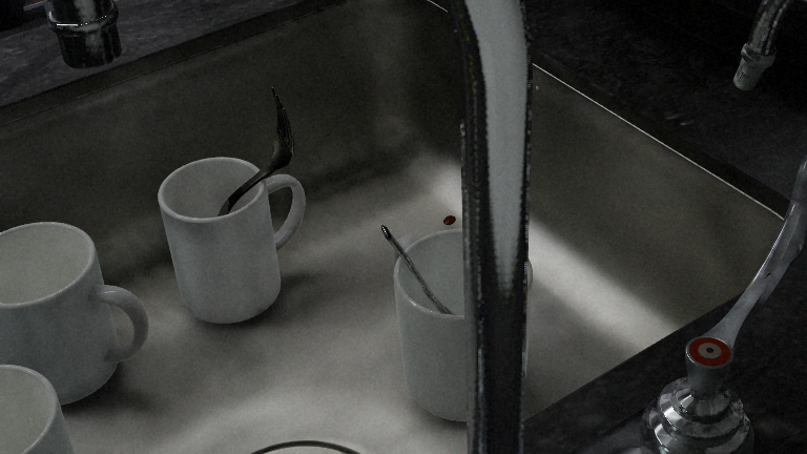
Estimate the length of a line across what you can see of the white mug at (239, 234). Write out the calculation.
Physical size ≈ 10.6 cm
Opposite edges: (221, 156), (258, 313)
Size in pixels = √((258 − 221)² + (313 − 156)²) = 161 px
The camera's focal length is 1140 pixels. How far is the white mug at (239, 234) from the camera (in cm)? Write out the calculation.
Depth = focal length × physical size / size in pixels = 1140 × 10.6 / 161 = 75.1 cm
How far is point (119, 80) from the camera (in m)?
0.74
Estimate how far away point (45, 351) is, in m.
0.67
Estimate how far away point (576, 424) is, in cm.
48.1
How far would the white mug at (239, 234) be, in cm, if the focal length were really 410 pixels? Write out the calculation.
Depth = focal length × physical size / size in pixels = 410 × 10.6 / 161 = 27.0 cm
